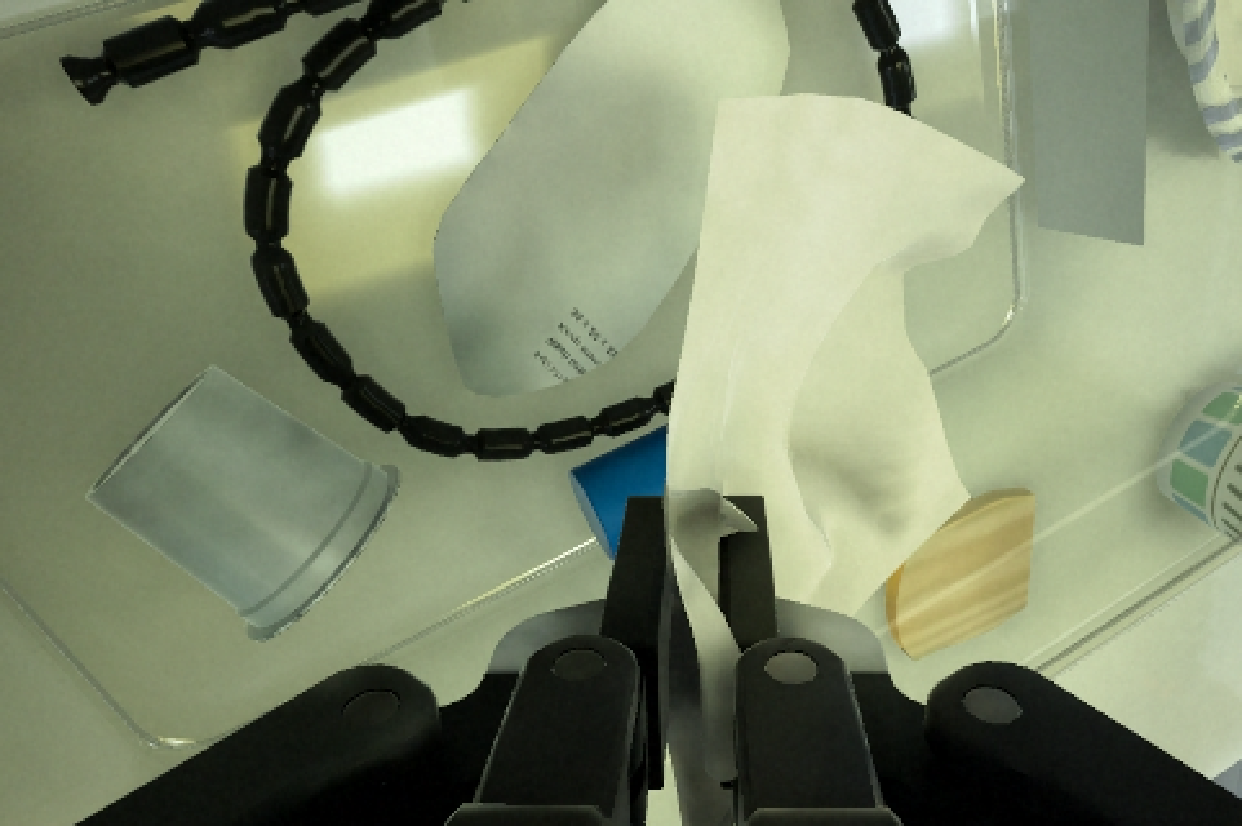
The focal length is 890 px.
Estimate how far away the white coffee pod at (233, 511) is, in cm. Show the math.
Actual size ≈ 3.9 cm
Edge pixels: (184, 570), (307, 425)
Apparent size = √((307 - 184)² + (570 - 425)²) = 190 px
Distance from the camera = focal length × actual size / apparent size = 890 × 3.9 / 190 = 18.3 cm
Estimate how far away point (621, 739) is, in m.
0.080
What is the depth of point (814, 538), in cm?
16.0
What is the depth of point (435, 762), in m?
0.085
